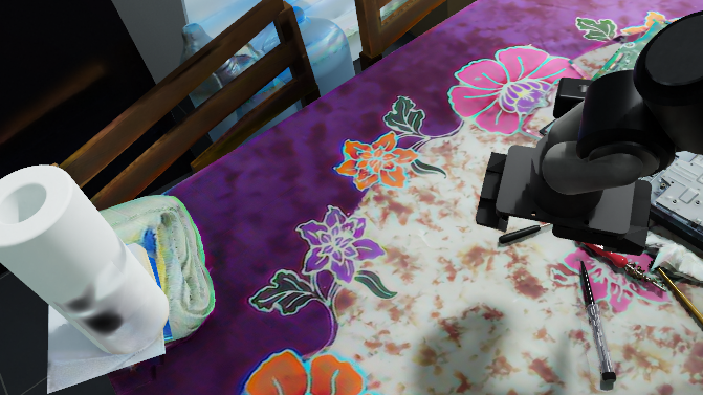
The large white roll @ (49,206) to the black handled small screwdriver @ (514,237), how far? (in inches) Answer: 18.4
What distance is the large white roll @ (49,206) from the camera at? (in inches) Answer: 18.4
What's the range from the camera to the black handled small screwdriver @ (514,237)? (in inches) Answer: 25.7
